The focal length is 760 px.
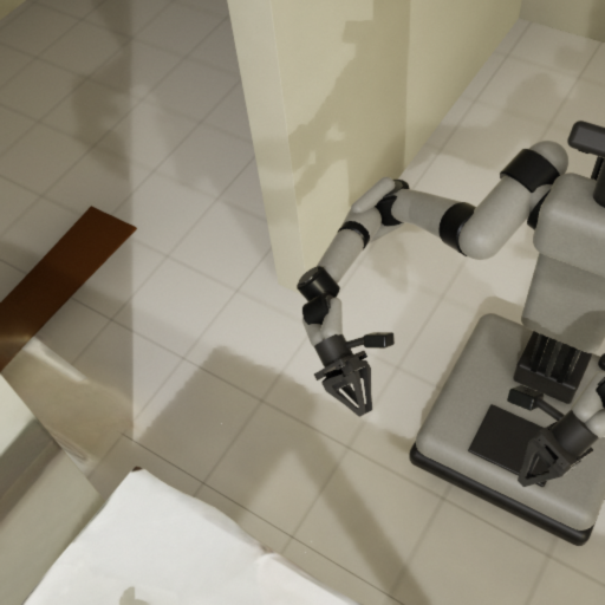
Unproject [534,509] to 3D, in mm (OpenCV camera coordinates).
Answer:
(583, 521, 1921)

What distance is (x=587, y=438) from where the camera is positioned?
43.56 inches

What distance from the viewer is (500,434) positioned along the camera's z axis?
1943 millimetres

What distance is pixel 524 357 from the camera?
197.5 cm

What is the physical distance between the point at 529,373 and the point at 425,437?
31.3 centimetres

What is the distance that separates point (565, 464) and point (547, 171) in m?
0.529

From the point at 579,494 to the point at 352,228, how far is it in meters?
0.900

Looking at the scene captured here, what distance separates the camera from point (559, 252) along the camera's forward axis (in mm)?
1352

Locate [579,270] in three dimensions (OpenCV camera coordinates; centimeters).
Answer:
(50.9, -6.0, 140.4)

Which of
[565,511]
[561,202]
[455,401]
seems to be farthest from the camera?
[455,401]

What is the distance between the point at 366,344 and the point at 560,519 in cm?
88.0

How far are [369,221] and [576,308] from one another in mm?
438

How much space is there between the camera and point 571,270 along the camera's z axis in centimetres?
141.5

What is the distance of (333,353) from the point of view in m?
1.332

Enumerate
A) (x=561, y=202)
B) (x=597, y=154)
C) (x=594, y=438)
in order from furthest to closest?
1. (x=561, y=202)
2. (x=597, y=154)
3. (x=594, y=438)

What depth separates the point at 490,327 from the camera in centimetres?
213.2

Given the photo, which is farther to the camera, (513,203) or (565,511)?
(565,511)

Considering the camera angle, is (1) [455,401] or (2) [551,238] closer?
(2) [551,238]

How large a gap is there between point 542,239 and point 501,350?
78.6 centimetres

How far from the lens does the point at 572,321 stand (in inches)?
60.15

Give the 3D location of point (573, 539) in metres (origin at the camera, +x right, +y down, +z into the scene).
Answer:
(0.670, 0.585, 1.889)

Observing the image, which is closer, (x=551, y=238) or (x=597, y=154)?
(x=597, y=154)

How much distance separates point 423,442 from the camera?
1968 millimetres
